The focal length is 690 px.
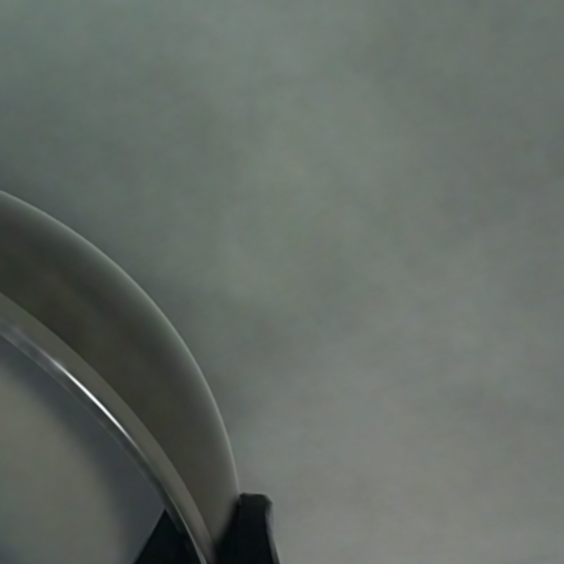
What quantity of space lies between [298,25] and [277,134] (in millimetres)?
21

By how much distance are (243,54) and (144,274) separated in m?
0.06

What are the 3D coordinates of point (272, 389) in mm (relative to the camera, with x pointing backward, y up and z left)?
(-168, -26, 2)

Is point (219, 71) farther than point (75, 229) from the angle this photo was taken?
No

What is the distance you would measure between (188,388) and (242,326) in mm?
55

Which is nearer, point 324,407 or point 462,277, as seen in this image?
point 462,277

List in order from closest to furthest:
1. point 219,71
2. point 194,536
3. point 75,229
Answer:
point 194,536 < point 219,71 < point 75,229

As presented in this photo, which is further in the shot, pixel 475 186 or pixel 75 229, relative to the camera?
pixel 75 229

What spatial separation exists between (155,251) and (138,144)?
0.080 feet

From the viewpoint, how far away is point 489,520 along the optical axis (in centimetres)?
17.5

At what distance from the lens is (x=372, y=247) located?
0.15 meters

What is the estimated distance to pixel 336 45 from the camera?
0.13 metres

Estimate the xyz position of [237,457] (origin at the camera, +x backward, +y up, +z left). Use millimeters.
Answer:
(-180, -46, 11)

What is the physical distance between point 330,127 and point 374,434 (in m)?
0.08

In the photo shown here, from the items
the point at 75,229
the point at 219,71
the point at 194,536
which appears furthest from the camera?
the point at 75,229

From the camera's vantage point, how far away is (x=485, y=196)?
13.7cm

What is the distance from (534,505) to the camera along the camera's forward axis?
17.1cm

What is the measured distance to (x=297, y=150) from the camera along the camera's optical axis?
0.14m

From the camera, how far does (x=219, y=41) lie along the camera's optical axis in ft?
0.43

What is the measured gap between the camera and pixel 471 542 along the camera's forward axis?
0.590 feet

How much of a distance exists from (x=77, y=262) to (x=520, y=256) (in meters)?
0.09

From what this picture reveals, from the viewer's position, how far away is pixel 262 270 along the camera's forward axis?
153mm

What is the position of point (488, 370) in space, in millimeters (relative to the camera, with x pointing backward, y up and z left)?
(-155, -20, -47)
